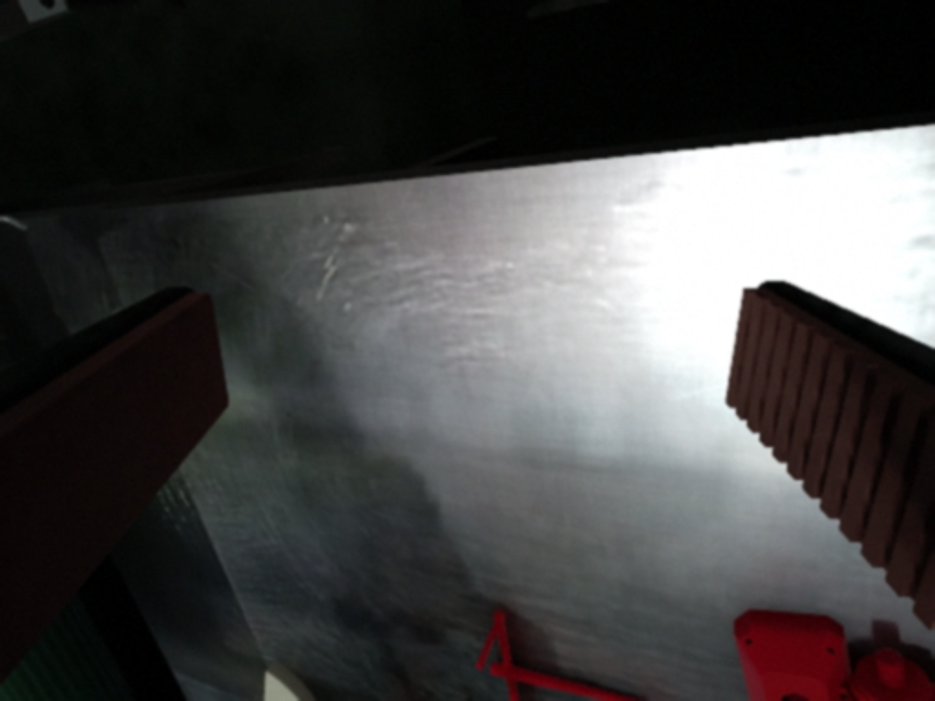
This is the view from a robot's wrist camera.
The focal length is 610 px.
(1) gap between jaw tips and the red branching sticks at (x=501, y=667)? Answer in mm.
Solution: 289 mm
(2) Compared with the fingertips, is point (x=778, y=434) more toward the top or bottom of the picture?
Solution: bottom
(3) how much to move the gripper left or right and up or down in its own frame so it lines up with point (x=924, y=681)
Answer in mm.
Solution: right 165 mm; down 157 mm
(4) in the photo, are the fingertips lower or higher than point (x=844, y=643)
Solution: higher
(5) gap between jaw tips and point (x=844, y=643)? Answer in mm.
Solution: 226 mm
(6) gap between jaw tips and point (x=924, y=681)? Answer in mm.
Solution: 235 mm
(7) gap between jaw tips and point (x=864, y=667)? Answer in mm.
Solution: 232 mm
